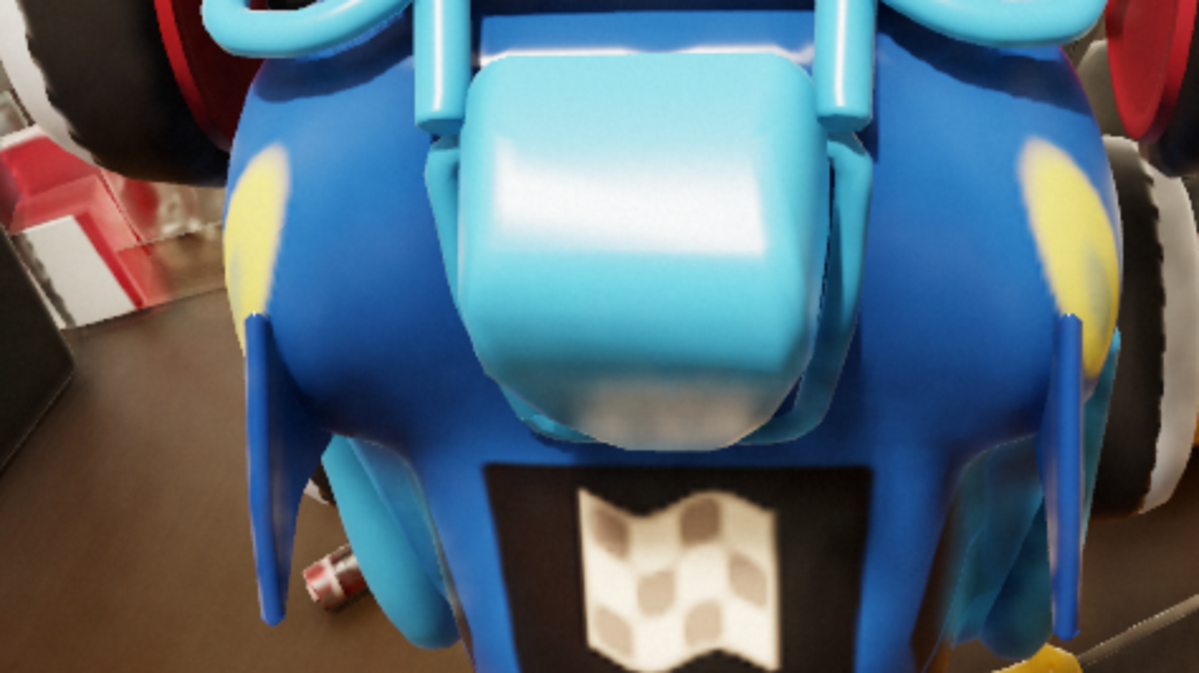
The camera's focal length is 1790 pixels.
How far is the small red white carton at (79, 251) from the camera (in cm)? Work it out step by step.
Actual size ≈ 6.4 cm
Edges: (44, 192), (118, 315)
Size in the image = sqrt((118 - 44)^2 + (315 - 192)^2) = 144 px
Distance from the camera = focal length * actual size / size in the image = 1790 * 6.4 / 144 = 79.6 cm
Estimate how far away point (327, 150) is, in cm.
12.9
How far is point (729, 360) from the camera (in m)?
0.121
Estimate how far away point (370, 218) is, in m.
0.130
